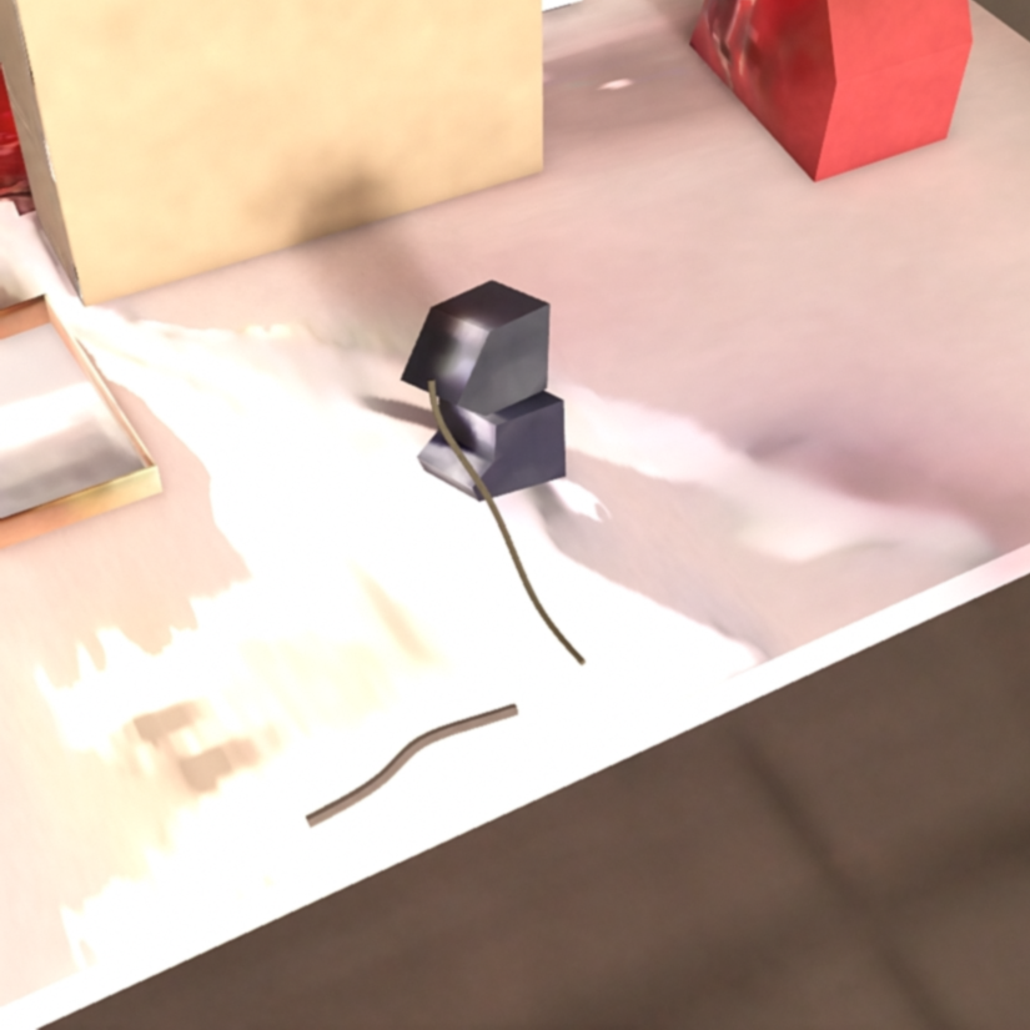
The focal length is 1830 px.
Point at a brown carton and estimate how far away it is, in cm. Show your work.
Location: (328, 34)
Endpoints: (12, 115), (541, 0)
Apparent size = √((541 − 12)² + (115 − 0)²) = 541 px
True size ≈ 40.7 cm
Depth = focal length × true size ÷ apparent size = 1830 × 40.7 ÷ 541 = 137.7 cm
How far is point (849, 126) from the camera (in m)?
1.53
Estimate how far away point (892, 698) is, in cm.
208.1
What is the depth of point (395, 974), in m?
1.81
